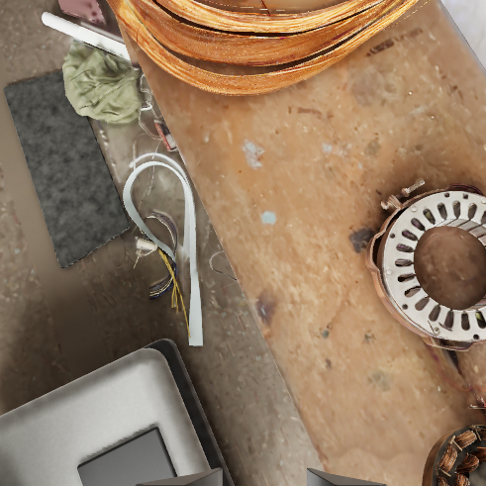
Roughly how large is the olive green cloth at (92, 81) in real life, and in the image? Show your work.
Real size ~ 21.1 cm
Endpoints: (63, 73), (139, 96)
Size in the image = sqrt((139 - 63)**2 + (96 - 73)**2) = 79 px
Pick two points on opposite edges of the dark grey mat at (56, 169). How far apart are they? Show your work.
Real size ~ 19.0 cm
Endpoints: (31, 178), (102, 155)
Size in the image = sqrt((102 - 31)**2 + (178 - 155)**2) = 75 px
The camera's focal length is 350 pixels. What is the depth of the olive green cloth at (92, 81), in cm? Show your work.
Depth = focal length * real size / size in the image = 350 * 21.1 / 79 = 93.5 cm
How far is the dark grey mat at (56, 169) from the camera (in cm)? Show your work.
Depth = focal length * real size / size in the image = 350 * 19.0 / 75 = 88.7 cm
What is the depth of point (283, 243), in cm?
34.8
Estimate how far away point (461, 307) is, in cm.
33.9
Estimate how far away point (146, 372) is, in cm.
62.7
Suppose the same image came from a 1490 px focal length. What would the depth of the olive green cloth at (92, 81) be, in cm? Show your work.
Depth = focal length * real size / size in the image = 1490 * 21.1 / 79 = 398.0 cm
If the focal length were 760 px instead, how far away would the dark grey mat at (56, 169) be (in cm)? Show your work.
Depth = focal length * real size / size in the image = 760 * 19.0 / 75 = 192.5 cm
